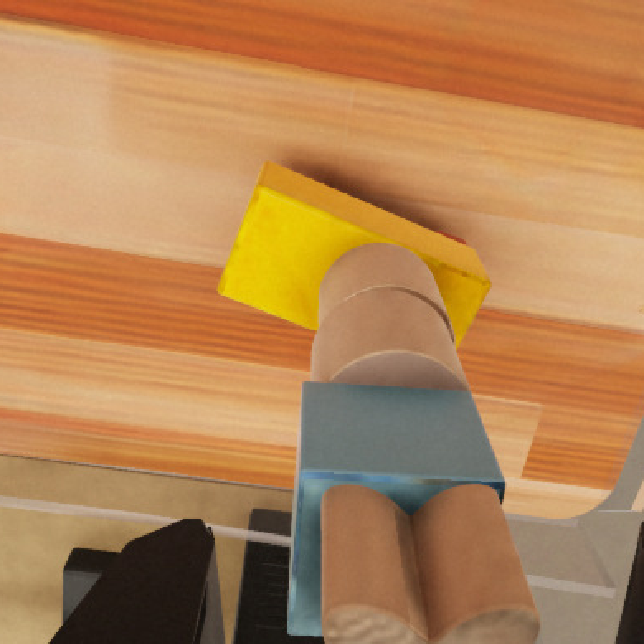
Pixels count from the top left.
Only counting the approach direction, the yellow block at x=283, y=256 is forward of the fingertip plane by 10 cm.
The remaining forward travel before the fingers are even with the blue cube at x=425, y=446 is 2 cm.
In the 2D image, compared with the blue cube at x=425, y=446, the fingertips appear lower.
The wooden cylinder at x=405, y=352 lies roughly 4 cm from the fingertips.
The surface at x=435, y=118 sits 23 cm from the camera.
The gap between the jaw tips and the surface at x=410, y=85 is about 16 cm.
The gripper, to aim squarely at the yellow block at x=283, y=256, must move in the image up.
